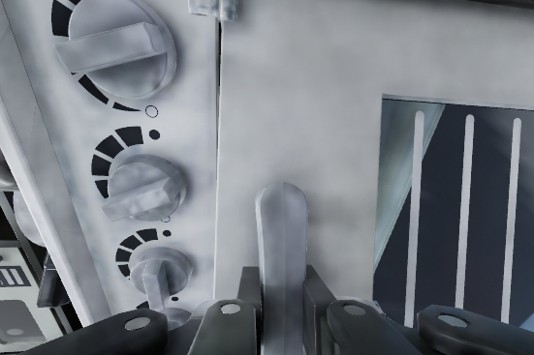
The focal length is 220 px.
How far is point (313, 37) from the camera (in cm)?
10.4
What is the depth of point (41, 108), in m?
0.11
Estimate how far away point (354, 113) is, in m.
0.11
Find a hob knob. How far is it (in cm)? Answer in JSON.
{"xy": [109, 56], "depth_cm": 8.5}
